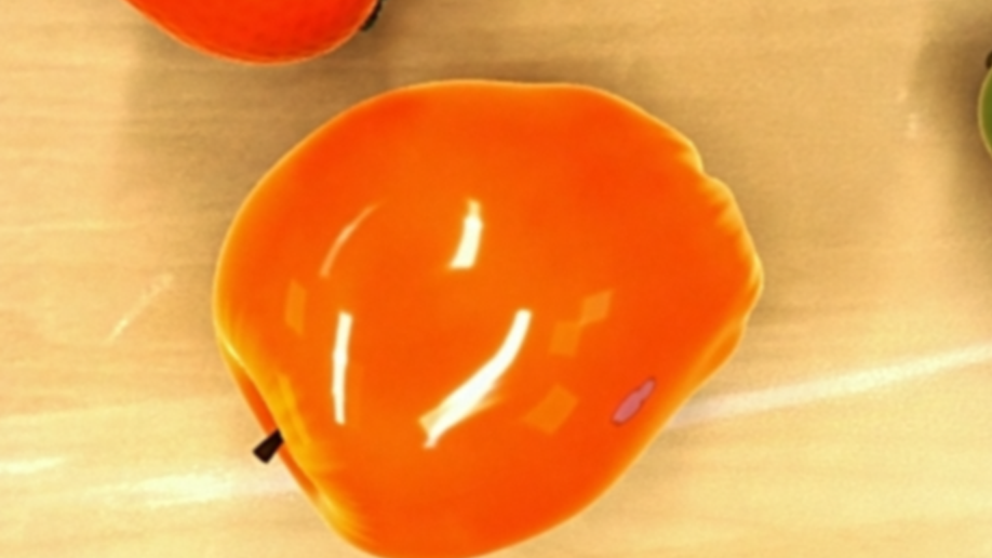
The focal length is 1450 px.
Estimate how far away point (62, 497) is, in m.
0.289
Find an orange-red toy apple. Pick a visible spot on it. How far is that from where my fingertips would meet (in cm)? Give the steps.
Where the fingertips would meet: pixel (519, 349), depth ~ 10.8 cm
Orange-red toy apple: pixel (579, 231), depth ~ 21.4 cm
Ahead = object depth - fingertip depth = 21.4 - 10.8 = 10.6 cm
Right of the fingertips ~ 1.0 cm
Down from the fingertips ~ -0.8 cm
Total distance = sqrt(ahead**2 + right**2 + down**2) = sqrt(10.6**2 + 1.0**2 + (-0.8)**2) = 10.7 cm
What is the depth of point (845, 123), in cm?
27.9
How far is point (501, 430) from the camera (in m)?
0.211
